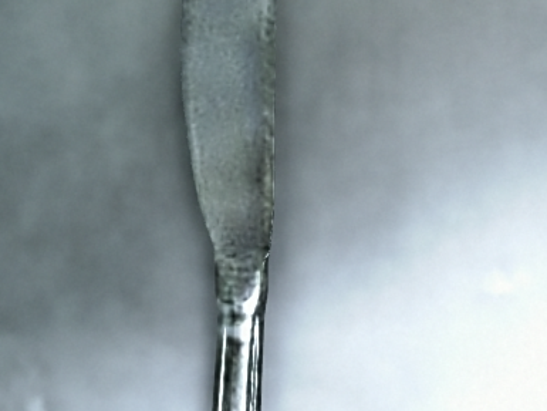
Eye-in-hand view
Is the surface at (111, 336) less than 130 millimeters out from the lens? no
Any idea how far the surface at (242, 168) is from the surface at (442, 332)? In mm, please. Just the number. 59
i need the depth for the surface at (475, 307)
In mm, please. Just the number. 266
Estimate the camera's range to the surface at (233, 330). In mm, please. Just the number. 261
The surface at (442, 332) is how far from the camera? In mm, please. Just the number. 267
